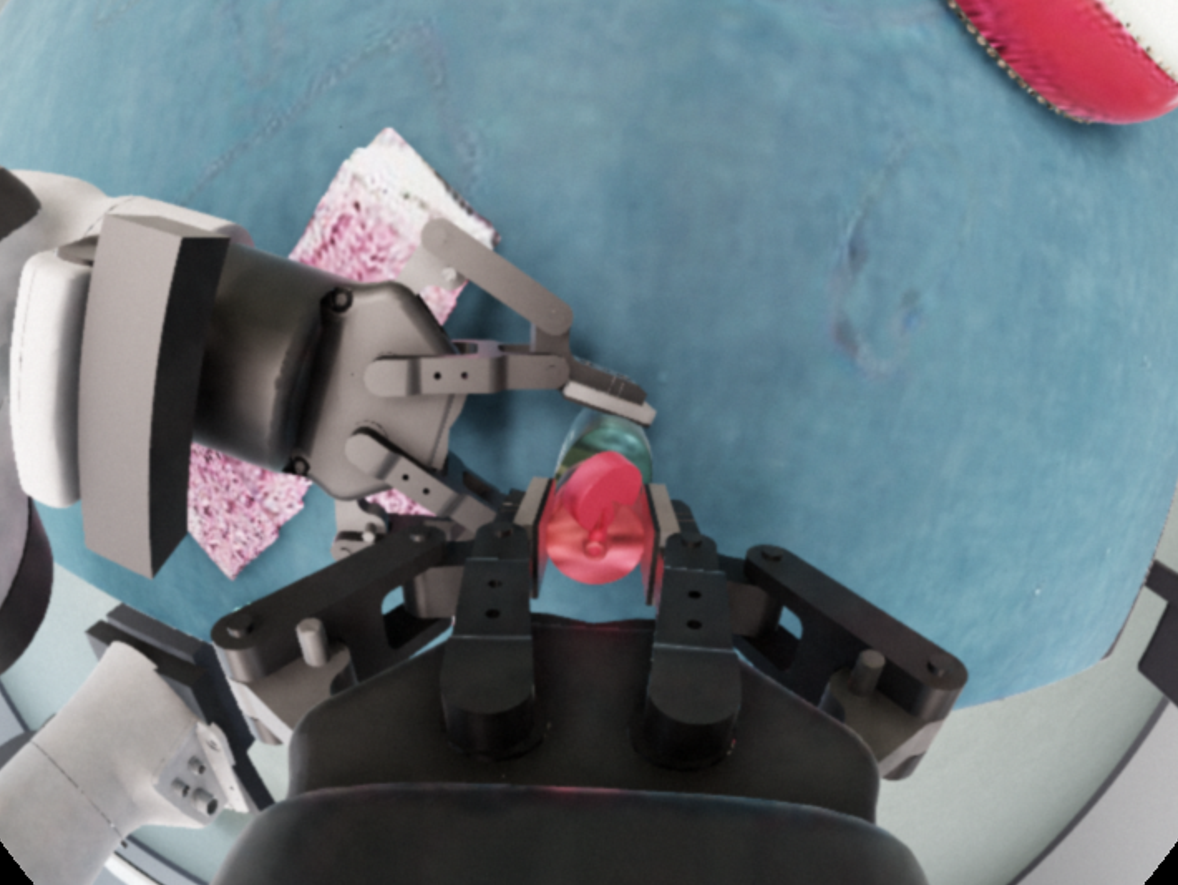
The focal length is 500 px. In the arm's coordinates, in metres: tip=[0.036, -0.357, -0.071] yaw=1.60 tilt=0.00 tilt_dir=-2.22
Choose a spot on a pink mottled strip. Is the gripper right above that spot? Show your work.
Pink mottled strip: at (405, 185)
Spot straight below the gripper: (597, 498)
Offset right in the picture ≈ -0.099 m
Offset up in the picture ≈ 0.120 m
Picture right, in the arm's axes = (cos(yaw), sin(yaw)) = (cos(1.60), sin(1.60)) = (-0.029, 1.000)
Picture up, in the arm's axes = (-sin(yaw), cos(yaw)) = (-1.000, -0.029)
Move = offset right * picture right + offset up * picture up = -0.099 * (-0.029, 1.000) + 0.120 * (-1.000, -0.029) = (-0.117, -0.102) m
New position = tip + move = (0.036, -0.357) + (-0.117, -0.102) = (-0.081, -0.459) m
Length of the move = sqrt((-0.117)^2 + (-0.102)^2) = 0.155 m
Lined up (within 0.02 m)? 0.155 >= 0.02, so no
